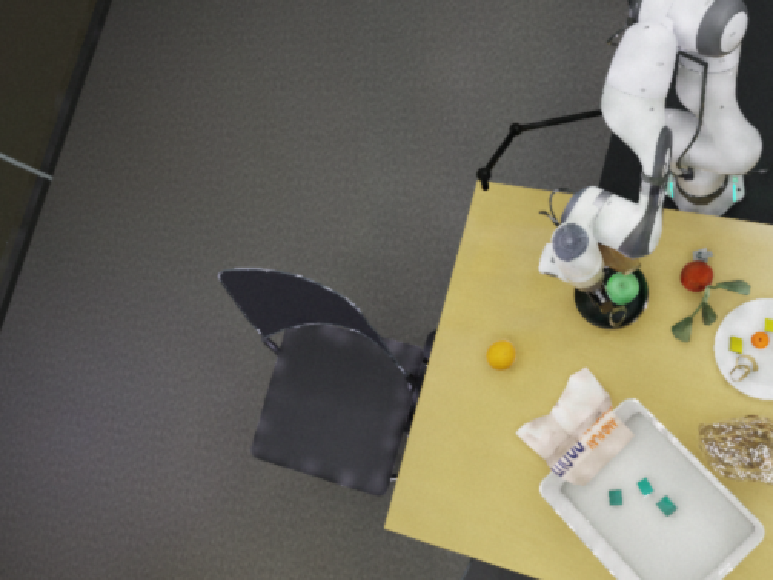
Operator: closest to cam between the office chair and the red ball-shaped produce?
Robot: the red ball-shaped produce
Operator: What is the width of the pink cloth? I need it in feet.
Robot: 0.7 feet
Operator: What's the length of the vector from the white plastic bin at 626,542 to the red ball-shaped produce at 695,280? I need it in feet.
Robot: 2.0 feet
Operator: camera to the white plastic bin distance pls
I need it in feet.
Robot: 5.9 feet
